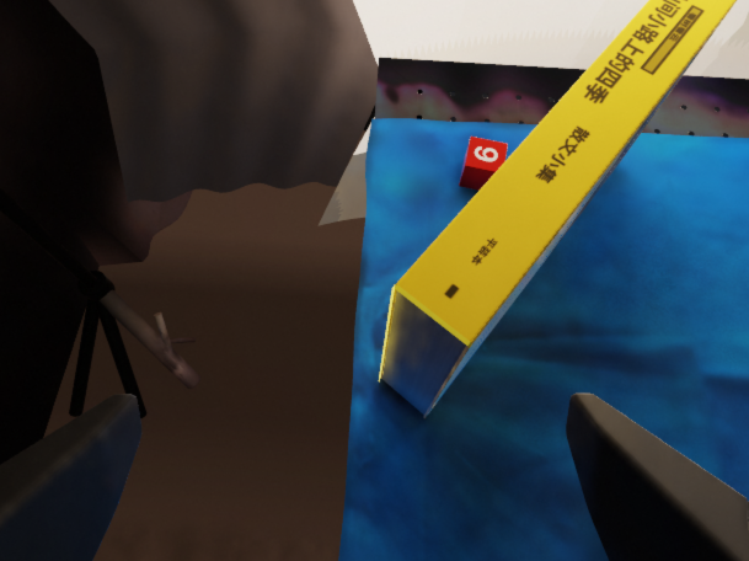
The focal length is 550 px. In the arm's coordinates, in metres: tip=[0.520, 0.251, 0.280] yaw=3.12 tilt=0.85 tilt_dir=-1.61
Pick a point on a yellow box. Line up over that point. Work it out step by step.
Yellow box: at (481, 282)
Where the gripper would land: (356, 488)
Error right in the image ≈ 0.051 m
Error up in the image ≈ 0.067 m
Image right, in the arm's axes = (cos(yaw), sin(yaw)) = (cos(3.12), sin(3.12)) = (-1.000, 0.022)
Image up, in the arm's axes = (-sin(yaw), cos(yaw)) = (-0.022, -1.000)
Move = error right × image right + error up × image up = 0.051 × (-1.000, 0.022) + 0.067 × (-0.022, -1.000) = (-0.052, -0.066) m
New position = tip + move = (0.520, 0.251) + (-0.052, -0.066) = (0.468, 0.185) m
Length of the move = √((-0.052)² + (-0.066)²) = 0.084 m
Already lined up (within 0.02 m)? 0.084 ≥ 0.02, so no
